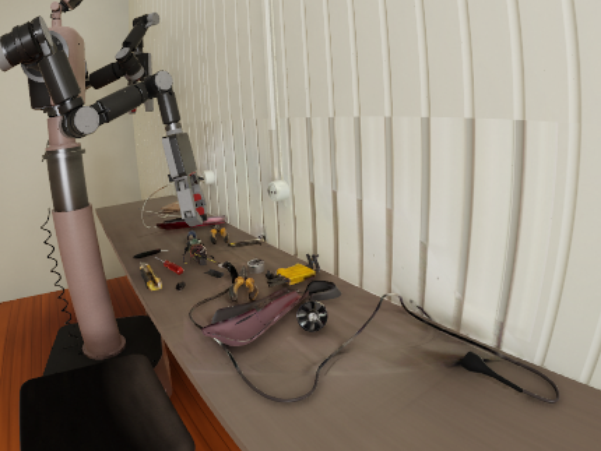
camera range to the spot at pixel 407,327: 26 inches
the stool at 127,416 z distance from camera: 32 inches
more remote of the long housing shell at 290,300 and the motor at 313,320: the long housing shell
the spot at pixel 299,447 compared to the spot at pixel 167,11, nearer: the spot at pixel 299,447
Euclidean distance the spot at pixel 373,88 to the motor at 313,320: 17 inches
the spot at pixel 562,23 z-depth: 15 inches
